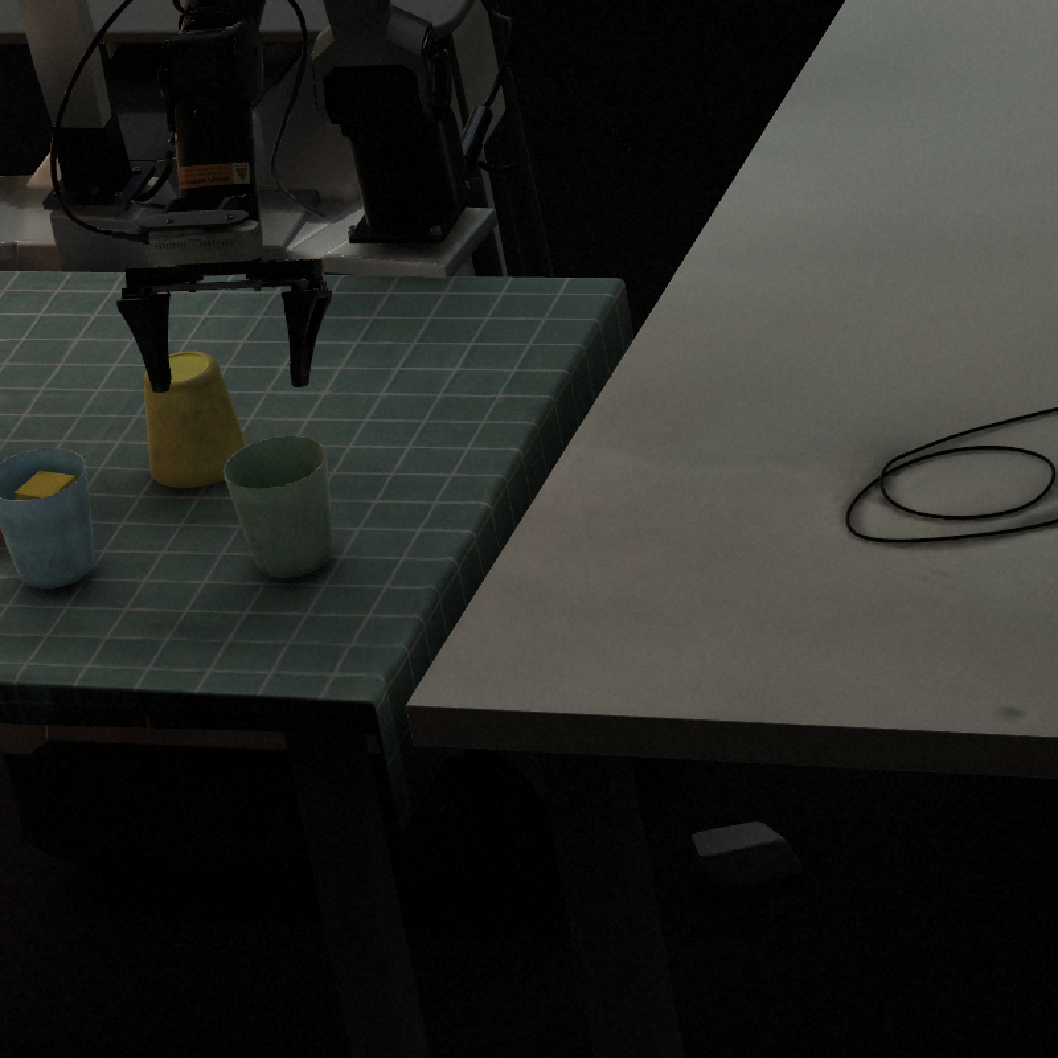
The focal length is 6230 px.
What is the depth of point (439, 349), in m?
4.769
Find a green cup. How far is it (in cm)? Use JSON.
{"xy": [286, 525], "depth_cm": 447.5}
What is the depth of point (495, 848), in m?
5.363
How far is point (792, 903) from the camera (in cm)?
537.9
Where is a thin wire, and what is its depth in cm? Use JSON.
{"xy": [1012, 419], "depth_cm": 451.1}
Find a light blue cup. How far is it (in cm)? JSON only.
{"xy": [66, 552], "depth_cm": 453.7}
